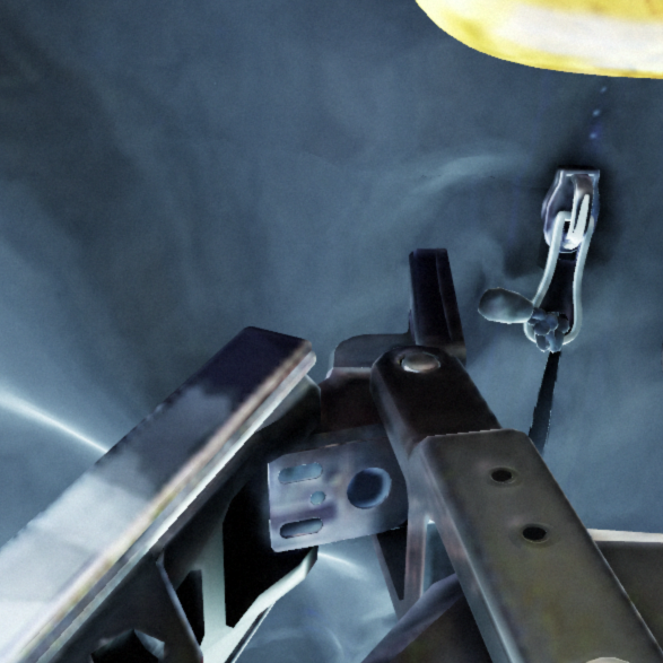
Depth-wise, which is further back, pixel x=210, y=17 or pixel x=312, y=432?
pixel x=210, y=17
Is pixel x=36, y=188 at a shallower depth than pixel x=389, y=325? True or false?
True.
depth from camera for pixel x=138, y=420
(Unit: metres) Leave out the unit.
0.180
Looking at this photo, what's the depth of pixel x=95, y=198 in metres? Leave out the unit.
0.164
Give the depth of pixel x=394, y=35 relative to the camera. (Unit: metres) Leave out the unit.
0.150
